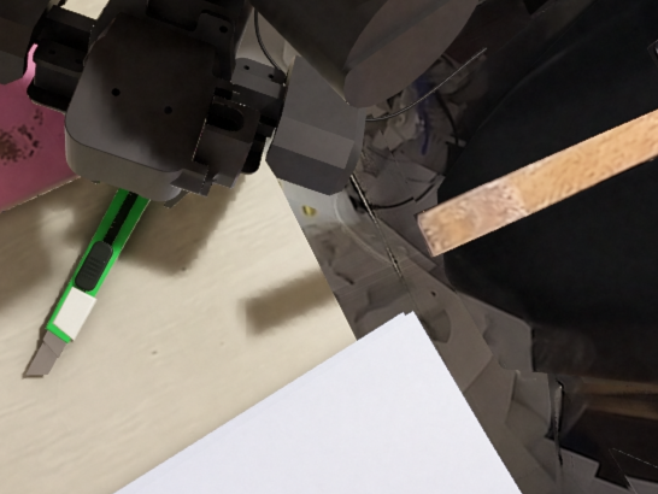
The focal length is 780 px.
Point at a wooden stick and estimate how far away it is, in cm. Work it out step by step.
Position in the image: (494, 203)
Opposite edges: (557, 153), (575, 193)
Size in the image = sqrt((575 - 557)^2 + (193 - 153)^2) = 44 px
Physical size ≈ 2.0 cm
Distance from the camera = focal length * physical size / size in the image = 780 * 2.0 / 44 = 35.5 cm
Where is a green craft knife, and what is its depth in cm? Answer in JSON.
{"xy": [118, 211], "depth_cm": 42.7}
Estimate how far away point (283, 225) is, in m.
0.445
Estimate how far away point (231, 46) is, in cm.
30.2
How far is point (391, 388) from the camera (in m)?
0.437
